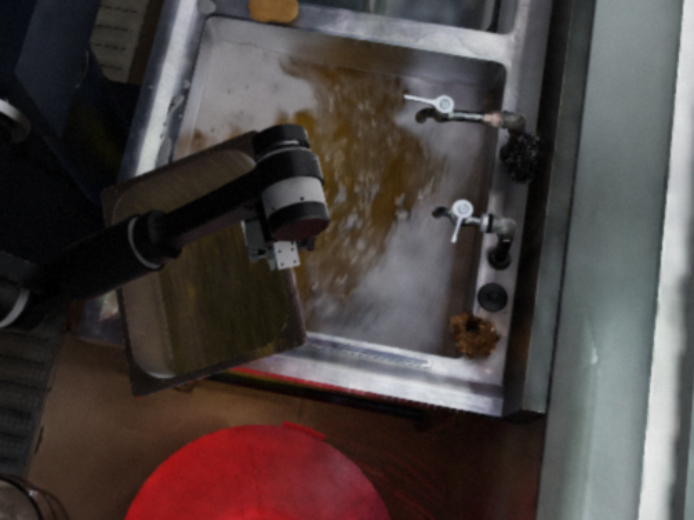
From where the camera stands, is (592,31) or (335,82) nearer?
(592,31)

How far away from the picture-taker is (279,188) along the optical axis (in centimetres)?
85.9

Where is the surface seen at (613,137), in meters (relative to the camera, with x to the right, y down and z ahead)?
(0.380, -0.176, 1.316)

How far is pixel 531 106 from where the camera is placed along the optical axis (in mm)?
1516

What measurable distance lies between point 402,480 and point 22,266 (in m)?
1.36

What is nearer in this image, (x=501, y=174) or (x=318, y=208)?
(x=318, y=208)

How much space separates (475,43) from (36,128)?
73.6cm

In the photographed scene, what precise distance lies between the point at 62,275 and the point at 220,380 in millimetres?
1006

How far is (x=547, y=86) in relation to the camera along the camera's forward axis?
1.48 meters

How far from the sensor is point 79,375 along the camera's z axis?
2.17m

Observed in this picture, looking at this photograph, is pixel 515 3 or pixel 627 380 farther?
pixel 515 3

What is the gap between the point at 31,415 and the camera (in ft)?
7.04

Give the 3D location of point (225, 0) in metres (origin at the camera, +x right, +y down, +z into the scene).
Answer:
(-0.210, -0.450, 1.548)

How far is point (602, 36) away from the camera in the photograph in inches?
53.40

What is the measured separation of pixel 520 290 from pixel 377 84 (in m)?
0.48

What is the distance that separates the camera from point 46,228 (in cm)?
199.4

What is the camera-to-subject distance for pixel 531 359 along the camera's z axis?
1.25 meters
